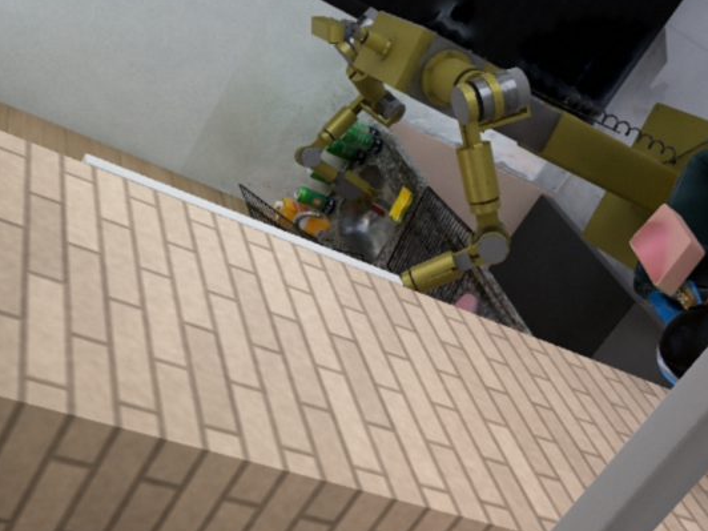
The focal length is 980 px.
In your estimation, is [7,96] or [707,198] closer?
[707,198]

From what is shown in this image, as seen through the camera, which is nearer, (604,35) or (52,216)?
(52,216)

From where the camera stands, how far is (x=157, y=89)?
330.5 cm

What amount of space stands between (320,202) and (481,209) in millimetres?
1386

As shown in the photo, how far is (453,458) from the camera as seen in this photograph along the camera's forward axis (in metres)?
1.57

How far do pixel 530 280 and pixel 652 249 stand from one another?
4.159 ft

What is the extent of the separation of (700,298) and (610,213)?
2.456ft

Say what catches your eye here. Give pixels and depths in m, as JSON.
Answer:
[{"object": "pink rectangular block", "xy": [666, 254], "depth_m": 2.493}, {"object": "green can", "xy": [316, 198], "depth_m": 3.577}]

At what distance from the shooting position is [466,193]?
2.27 meters

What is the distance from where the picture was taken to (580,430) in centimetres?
195.0

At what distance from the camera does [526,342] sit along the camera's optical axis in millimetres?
2200

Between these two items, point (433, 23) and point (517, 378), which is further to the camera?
point (433, 23)

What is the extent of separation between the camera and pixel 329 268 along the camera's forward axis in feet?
6.39

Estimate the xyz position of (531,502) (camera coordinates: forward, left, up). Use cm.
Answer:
(159.2, -28.9, -38.6)

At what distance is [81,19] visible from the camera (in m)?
3.12

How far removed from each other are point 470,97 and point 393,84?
1.031 ft

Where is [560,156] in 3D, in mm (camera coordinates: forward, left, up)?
(2770, -582, 306)

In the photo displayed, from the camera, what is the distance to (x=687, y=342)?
2.41 metres
